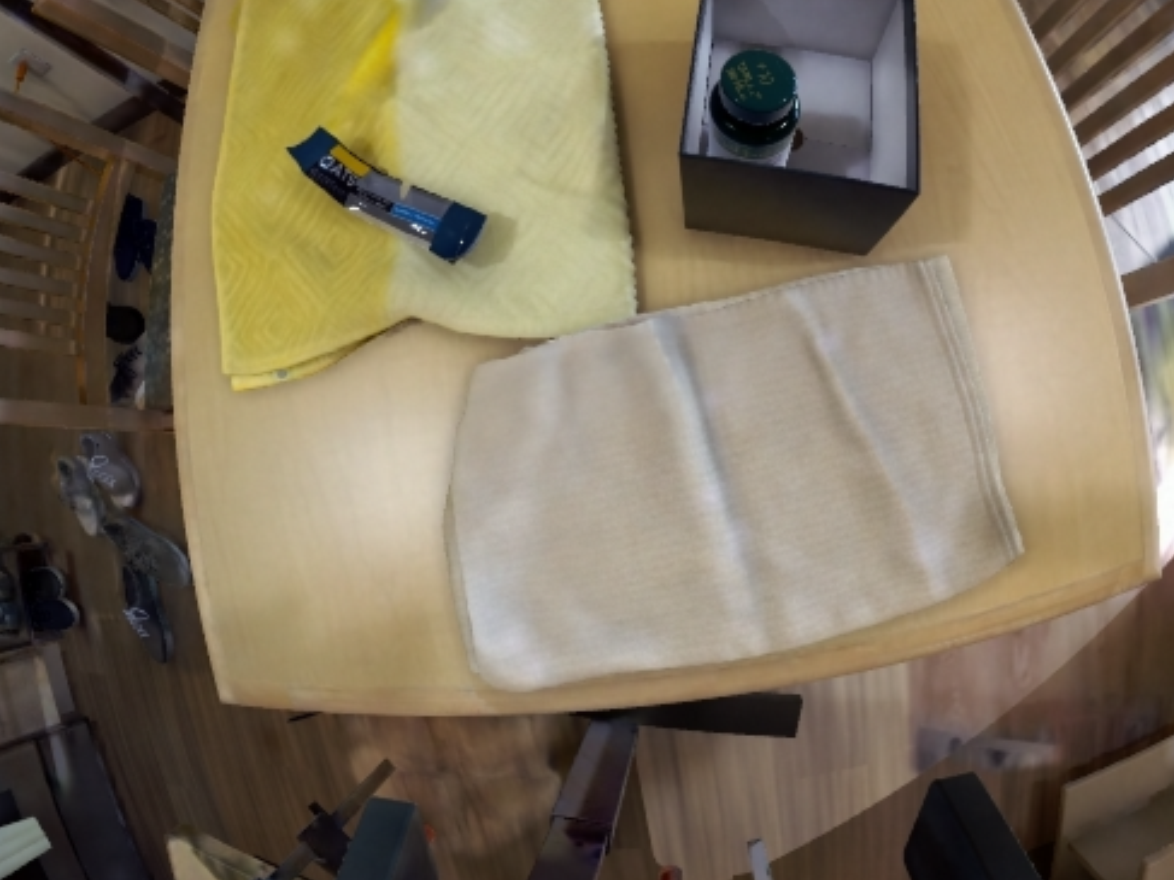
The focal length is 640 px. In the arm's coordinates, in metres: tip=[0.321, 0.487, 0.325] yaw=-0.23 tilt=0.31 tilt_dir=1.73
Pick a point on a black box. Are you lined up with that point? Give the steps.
Black box: pixel (842, 143)
Going straight down, the gripper lands at: (692, 543)
Gap right in the picture ≈ 0.105 m
Gap up in the picture ≈ 0.255 m
Picture right, in the arm's axes = (cos(yaw), sin(yaw)) = (cos(-0.23), sin(-0.23)) = (0.974, -0.228)
Picture up, in the arm's axes = (-sin(yaw), cos(yaw)) = (0.228, 0.974)
Move = gap right * picture right + gap up * picture up = 0.105 * (0.974, -0.228) + 0.255 * (0.228, 0.974) = (0.160, 0.224) m
Target = tip + move = (0.321, 0.487) + (0.160, 0.224) = (0.481, 0.711) m
Distance to move = sqrt(0.160^2 + 0.224^2) = 0.275 m
Lined up (within 0.02 m)? 0.275 >= 0.02, so no
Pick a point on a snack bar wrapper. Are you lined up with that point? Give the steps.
Snack bar wrapper: pixel (321, 153)
Going straight down, the gripper lands at: (692, 543)
Gap right in the picture ≈ -0.248 m
Gap up in the picture ≈ 0.253 m
Picture right, in the arm's axes = (cos(yaw), sin(yaw)) = (cos(-0.23), sin(-0.23)) = (0.974, -0.228)
Picture up, in the arm's axes = (-sin(yaw), cos(yaw)) = (0.228, 0.974)
Move = gap right * picture right + gap up * picture up = -0.248 * (0.974, -0.228) + 0.253 * (0.228, 0.974) = (-0.184, 0.303) m
Target = tip + move = (0.321, 0.487) + (-0.184, 0.303) = (0.137, 0.790) m
Distance to move = sqrt((-0.184)^2 + 0.303^2) = 0.354 m
Lined up (within 0.02 m)? 0.354 >= 0.02, so no
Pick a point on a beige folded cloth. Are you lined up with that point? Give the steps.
Beige folded cloth: pixel (567, 560)
Going straight down, the gripper lands at: (692, 543)
Gap right in the picture ≈ -0.075 m
Gap up in the picture ≈ -0.012 m
Picture right, in the arm's axes = (cos(yaw), sin(yaw)) = (cos(-0.23), sin(-0.23)) = (0.974, -0.228)
Picture up, in the arm's axes = (-sin(yaw), cos(yaw)) = (0.228, 0.974)
Move = gap right * picture right + gap up * picture up = -0.075 * (0.974, -0.228) + (-0.012) * (0.228, 0.974) = (-0.076, 0.005) m
Target = tip + move = (0.321, 0.487) + (-0.076, 0.005) = (0.245, 0.492) m
Distance to move = sqrt((-0.076)^2 + 0.005^2) = 0.076 m
Lined up (within 0.02 m)? 0.076 >= 0.02, so no
